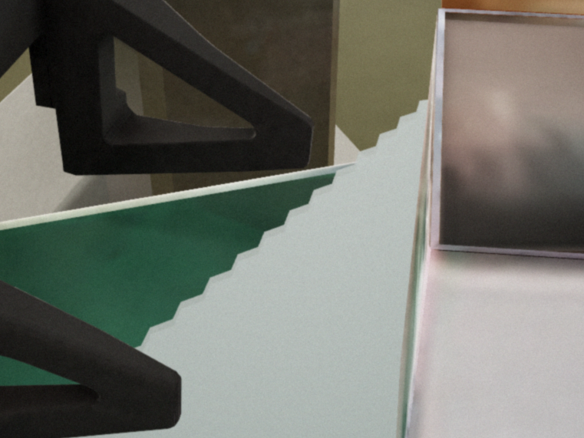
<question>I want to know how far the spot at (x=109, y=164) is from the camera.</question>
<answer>The camera is 11.7 in from the spot at (x=109, y=164).</answer>
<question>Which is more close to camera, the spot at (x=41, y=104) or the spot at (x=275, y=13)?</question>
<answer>That would be the spot at (x=41, y=104).</answer>
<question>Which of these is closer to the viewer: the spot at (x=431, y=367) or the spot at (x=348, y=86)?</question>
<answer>Going with the spot at (x=431, y=367).</answer>
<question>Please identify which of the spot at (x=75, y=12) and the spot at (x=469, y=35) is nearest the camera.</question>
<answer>It looks like the spot at (x=469, y=35) is nearer.</answer>
